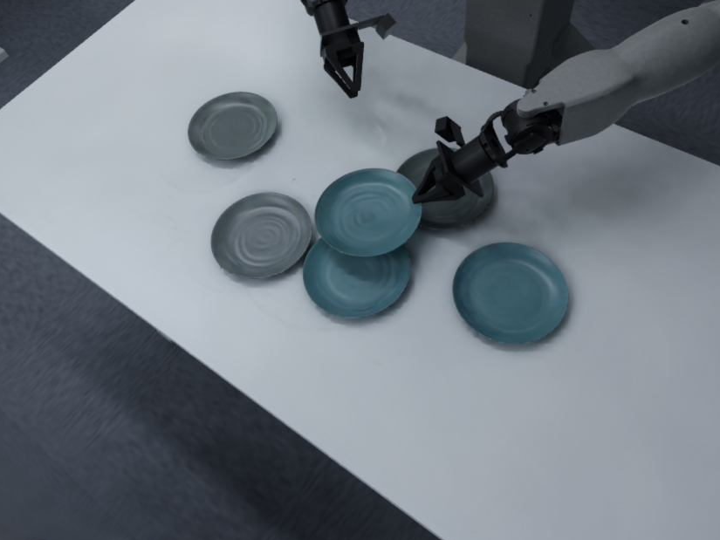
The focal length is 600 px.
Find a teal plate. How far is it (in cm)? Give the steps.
Location: (346, 220)
Edges: (314, 212), (421, 212)
Span in the image = 421 - 314 = 107 px
True span ≈ 18.4 cm
Distance from the camera = focal length · true span / span in the image = 600 · 18.4 / 107 = 103.2 cm
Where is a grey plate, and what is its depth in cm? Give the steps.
Location: (270, 224)
Edges: (212, 251), (310, 219)
Span in the image = √((310 - 212)² + (251 - 219)²) = 103 px
True span ≈ 18.4 cm
Distance from the camera = focal length · true span / span in the image = 600 · 18.4 / 103 = 107.2 cm
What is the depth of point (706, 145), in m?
2.017
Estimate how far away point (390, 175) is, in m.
1.057
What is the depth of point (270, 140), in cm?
121.1
